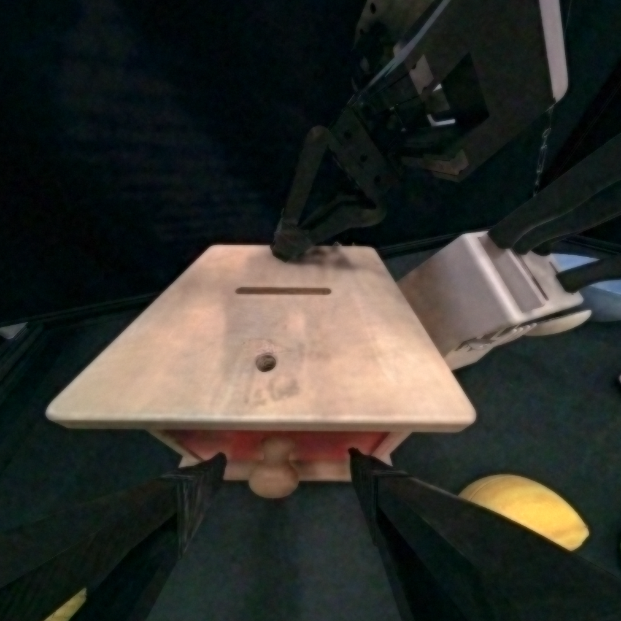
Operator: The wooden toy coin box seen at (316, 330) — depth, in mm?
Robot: 94
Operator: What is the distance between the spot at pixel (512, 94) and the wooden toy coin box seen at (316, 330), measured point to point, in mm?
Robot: 91
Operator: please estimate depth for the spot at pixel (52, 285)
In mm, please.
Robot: 227
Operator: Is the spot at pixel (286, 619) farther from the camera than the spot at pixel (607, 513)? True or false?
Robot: False
